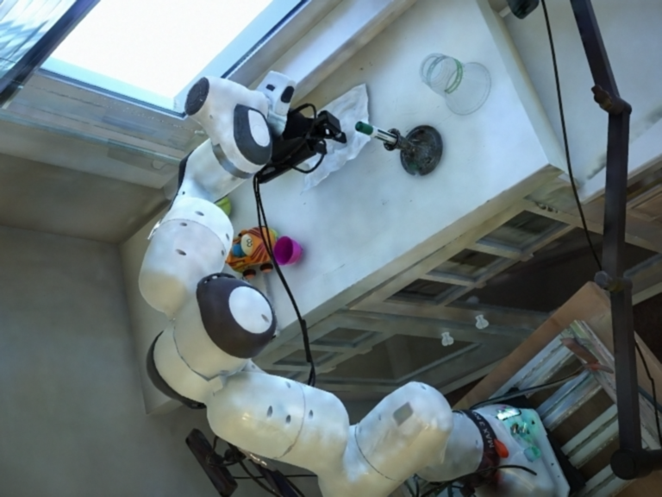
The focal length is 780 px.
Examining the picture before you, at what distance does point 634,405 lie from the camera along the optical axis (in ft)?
3.33

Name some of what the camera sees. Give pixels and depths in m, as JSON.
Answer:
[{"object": "dark metal candlestick", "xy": [413, 158], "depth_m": 1.418}, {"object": "clear container", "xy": [465, 93], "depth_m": 1.335}, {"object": "magenta small bowl", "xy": [285, 248], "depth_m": 1.627}]

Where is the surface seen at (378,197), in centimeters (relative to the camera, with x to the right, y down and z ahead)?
(9.1, -9.7, 148.8)

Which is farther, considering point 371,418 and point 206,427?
point 206,427

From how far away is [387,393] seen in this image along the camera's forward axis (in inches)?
96.51

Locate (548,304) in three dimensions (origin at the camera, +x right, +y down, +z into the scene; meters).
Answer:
(0.572, 0.146, 2.061)

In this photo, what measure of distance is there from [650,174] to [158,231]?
3.113 feet

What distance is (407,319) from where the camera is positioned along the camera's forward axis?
1.84 meters

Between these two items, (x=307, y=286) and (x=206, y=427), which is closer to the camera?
(x=307, y=286)

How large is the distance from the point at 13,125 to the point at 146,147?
11.73 inches

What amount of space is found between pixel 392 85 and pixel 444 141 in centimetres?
18.1

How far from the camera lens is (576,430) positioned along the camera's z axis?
4.568 feet

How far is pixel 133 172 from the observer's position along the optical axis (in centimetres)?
176.7

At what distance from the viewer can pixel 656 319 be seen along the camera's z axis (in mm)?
2163

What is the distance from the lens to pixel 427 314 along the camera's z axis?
1.82 meters

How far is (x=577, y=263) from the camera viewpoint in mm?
1840

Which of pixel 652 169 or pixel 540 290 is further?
pixel 540 290

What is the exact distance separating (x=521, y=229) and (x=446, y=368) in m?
0.86
